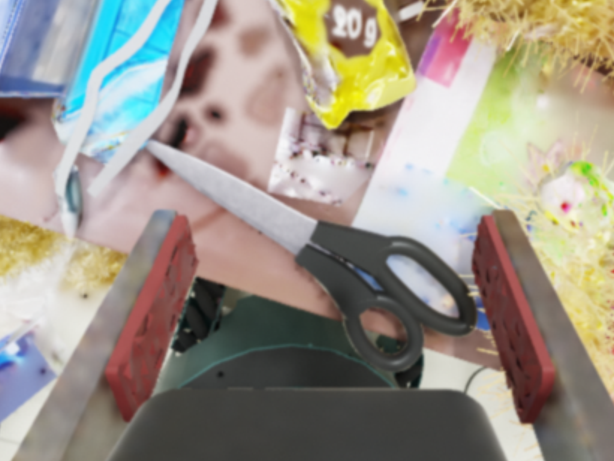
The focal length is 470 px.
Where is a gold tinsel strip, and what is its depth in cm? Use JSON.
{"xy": [571, 256], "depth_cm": 17.3}
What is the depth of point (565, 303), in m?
0.178
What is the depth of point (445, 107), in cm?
23.2
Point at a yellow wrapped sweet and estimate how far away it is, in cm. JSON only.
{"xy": [345, 56], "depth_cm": 19.8}
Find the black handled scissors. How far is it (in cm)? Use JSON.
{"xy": [267, 216], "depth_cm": 21.9}
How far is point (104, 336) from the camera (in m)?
0.080
